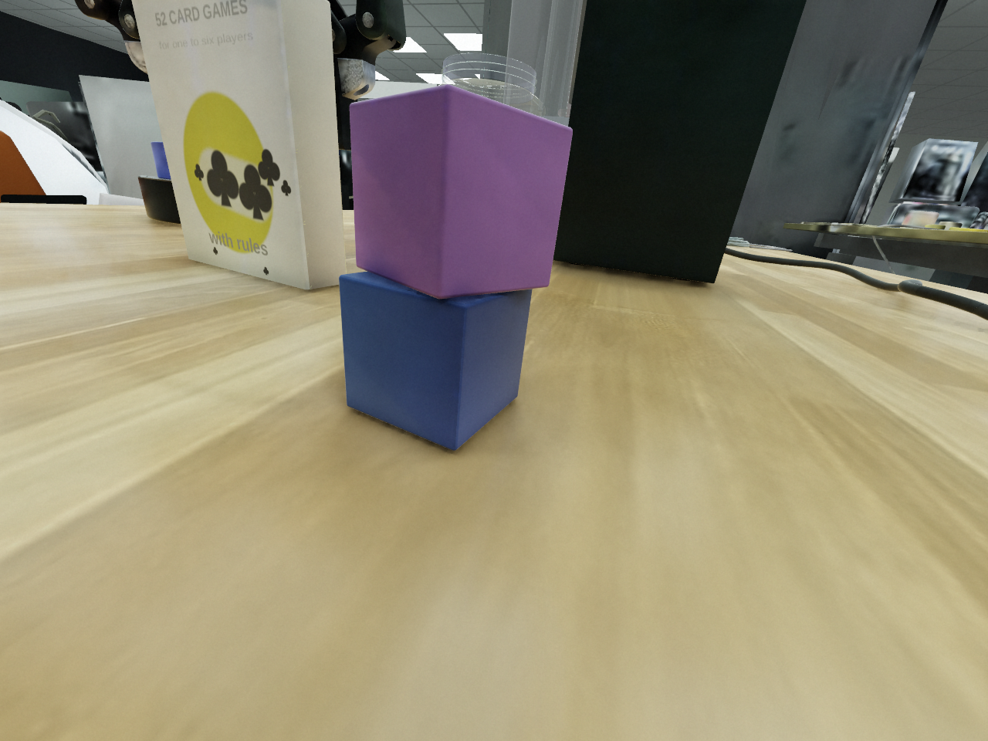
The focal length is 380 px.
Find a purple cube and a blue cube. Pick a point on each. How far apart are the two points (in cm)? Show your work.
Purple cube: pixel (436, 160), depth: about 4.8 cm
Blue cube: pixel (390, 345), depth: about 6.4 cm
Gap across the image: about 2.4 cm
Depth gap = 6.4 - 4.8 = 1.6 cm
Total distance = sqrt(gap across the image^2 + depth gap^2) = sqrt(2.4^2 + 1.6^2) = 2.9 cm
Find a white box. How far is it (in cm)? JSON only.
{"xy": [232, 133], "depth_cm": 14.4}
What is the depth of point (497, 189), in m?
0.055
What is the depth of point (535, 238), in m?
0.064
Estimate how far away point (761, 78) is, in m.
0.226
